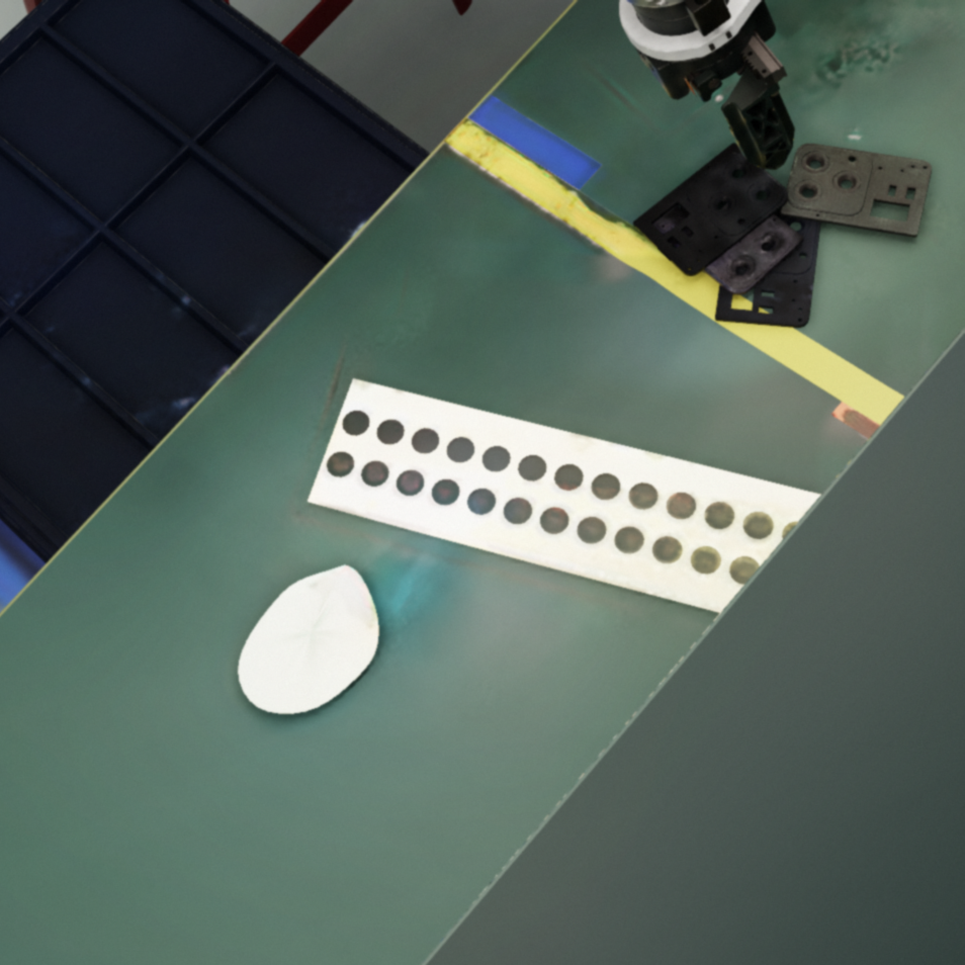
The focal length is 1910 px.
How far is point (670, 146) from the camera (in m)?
1.107
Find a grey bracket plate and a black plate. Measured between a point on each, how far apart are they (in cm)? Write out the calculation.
Grey bracket plate: at (863, 169), depth ≈ 107.1 cm
Black plate: at (710, 225), depth ≈ 107.1 cm
Offset across the image ≈ 9.1 cm
Depth offset = 107.1 - 107.1 = 0.0 cm
Distance = √(offset across the image² + depth offset²) = √(9.1² + 0.0²) = 9.1 cm
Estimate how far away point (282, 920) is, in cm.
97.6
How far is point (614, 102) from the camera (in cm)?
112.5
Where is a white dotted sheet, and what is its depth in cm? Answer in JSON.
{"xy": [464, 497], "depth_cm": 104.4}
